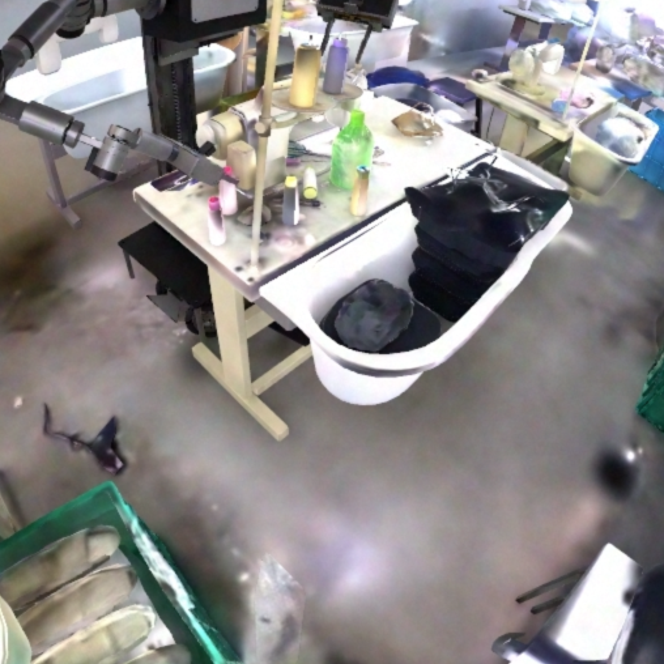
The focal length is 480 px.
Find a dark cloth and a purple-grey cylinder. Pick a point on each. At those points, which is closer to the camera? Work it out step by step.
Dark cloth: at (375, 311), depth ≈ 99.2 cm
Purple-grey cylinder: at (336, 54), depth ≈ 84.3 cm
Depths: 84.3 < 99.2
Closer to the camera: purple-grey cylinder
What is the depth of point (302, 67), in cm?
74.8
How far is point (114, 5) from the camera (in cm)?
82.1
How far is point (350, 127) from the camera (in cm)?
109.4
